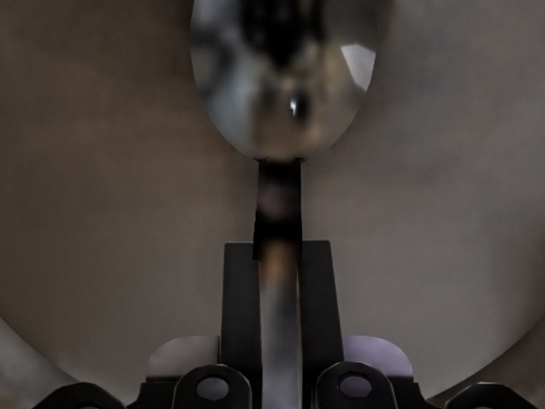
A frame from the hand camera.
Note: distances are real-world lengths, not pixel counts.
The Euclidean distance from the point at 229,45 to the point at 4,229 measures 112 millimeters.
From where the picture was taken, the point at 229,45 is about 128 millimeters away.
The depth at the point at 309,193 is 203 millimeters.
